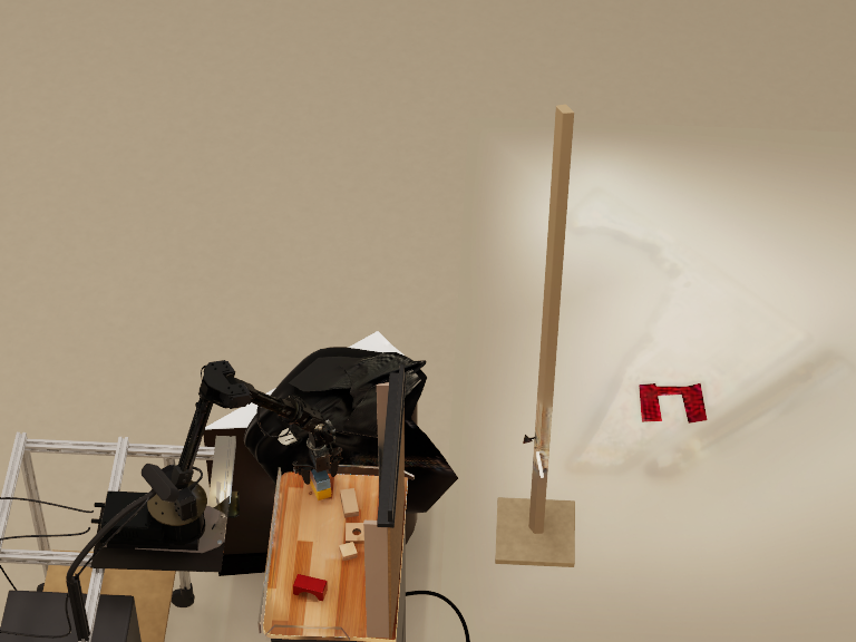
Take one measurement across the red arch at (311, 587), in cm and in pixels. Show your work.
True size: about 6.4 cm
Edges: (294, 583), (326, 591)
Apparent size = sqrt((326 - 294)^2 + (591 - 583)^2) = 33 px
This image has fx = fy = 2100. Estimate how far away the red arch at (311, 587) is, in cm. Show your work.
Depth = focal length * true size / apparent size = 2100 * 6.4 / 33 = 407.3 cm
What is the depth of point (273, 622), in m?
4.02
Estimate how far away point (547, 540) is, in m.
4.81
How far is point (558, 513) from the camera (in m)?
4.86
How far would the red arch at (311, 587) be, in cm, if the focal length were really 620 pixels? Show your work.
Depth = focal length * true size / apparent size = 620 * 6.4 / 33 = 120.2 cm
